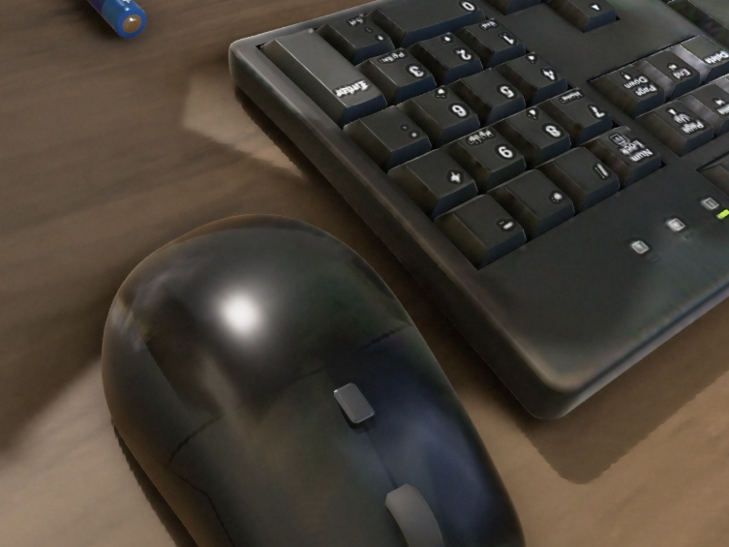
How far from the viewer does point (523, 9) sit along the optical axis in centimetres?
29.0

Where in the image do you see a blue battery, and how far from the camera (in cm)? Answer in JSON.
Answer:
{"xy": [123, 15], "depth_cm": 25.8}

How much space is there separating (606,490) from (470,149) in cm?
9.3

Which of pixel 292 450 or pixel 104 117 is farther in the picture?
pixel 104 117

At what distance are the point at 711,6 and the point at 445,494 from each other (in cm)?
22.6

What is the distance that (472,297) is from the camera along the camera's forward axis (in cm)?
20.2

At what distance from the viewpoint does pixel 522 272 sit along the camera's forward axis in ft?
0.687

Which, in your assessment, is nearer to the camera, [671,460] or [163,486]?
[163,486]

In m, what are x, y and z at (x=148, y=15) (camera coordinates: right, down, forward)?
(-0.068, -0.082, 0.275)

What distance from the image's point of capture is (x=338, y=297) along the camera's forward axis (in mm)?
169

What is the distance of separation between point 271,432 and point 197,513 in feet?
0.075

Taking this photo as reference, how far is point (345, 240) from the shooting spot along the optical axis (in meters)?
0.229

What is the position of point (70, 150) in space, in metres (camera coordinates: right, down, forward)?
(-0.079, -0.033, 0.232)

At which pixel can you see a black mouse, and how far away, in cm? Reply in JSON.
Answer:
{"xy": [270, 429], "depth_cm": 15.3}

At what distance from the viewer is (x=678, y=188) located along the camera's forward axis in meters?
0.240

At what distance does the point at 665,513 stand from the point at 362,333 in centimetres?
8.6

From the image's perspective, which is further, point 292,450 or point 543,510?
point 543,510

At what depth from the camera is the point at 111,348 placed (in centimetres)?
17.6

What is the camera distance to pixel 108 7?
260 mm
